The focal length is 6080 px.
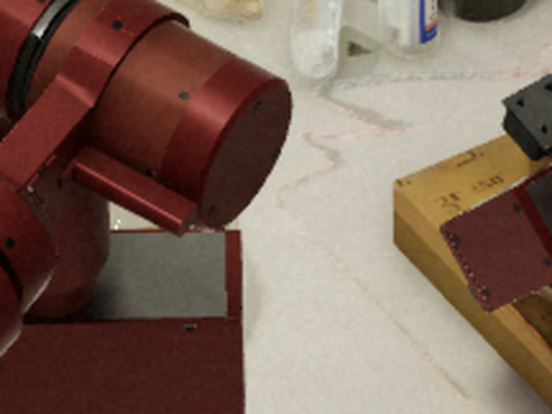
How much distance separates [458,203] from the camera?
271.4 cm

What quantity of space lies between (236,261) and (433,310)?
483 mm

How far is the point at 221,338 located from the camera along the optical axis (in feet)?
7.34

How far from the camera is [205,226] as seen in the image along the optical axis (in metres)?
2.09

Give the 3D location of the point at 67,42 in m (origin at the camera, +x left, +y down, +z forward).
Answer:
(0.072, -0.057, 2.092)

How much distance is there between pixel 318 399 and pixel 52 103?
0.61 m

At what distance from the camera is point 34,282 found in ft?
6.75

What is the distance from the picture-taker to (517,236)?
251.8cm

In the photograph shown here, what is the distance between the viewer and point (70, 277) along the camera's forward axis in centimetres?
220.5

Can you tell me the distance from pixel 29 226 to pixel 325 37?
789 millimetres

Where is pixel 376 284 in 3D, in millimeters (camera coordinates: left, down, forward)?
(-45, 35, 2732)

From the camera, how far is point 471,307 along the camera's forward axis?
2.70 m

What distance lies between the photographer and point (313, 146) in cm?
280.2

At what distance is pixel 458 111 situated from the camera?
110.97 inches

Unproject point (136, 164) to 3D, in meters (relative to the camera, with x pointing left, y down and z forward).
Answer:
(0.048, -0.014, 2.086)
